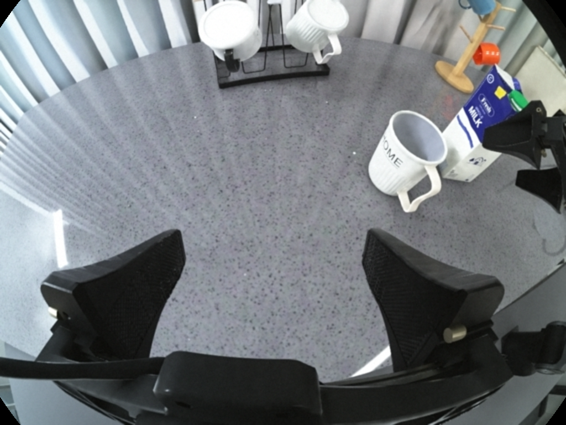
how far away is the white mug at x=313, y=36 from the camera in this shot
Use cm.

29.9 centimeters.

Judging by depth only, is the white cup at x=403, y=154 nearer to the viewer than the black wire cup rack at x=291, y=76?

Yes.

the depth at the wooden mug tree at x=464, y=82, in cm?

44.8 centimeters.

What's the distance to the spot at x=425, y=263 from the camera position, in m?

0.074 meters.

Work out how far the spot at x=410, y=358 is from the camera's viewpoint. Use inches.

2.5 inches.

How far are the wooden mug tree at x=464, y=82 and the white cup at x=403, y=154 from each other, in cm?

53.7 centimeters.

